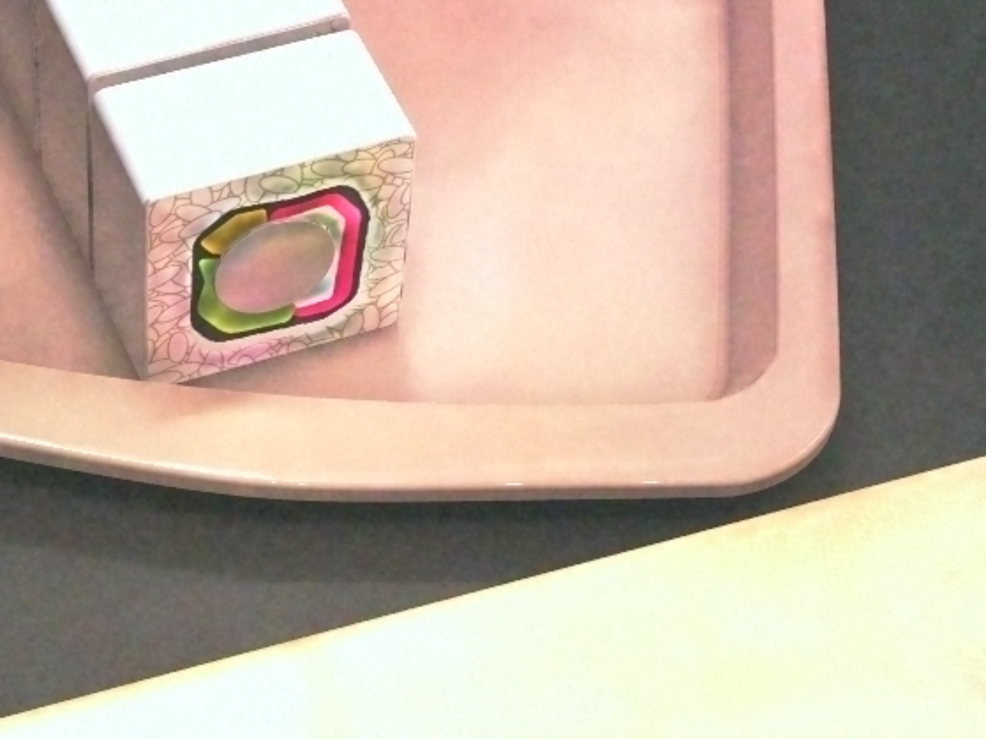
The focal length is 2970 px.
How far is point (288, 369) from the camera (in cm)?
39.9
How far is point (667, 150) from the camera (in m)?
0.431
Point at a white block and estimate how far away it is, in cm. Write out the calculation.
Position in the image: (187, 179)
Endpoints: (93, 247), (414, 170)
Apparent size = sqrt((414 - 93)^2 + (247 - 170)^2) = 330 px
Actual size: about 4.5 cm
Distance = focal length * actual size / apparent size = 2970 * 4.5 / 330 = 40.5 cm
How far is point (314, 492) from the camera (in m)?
0.375
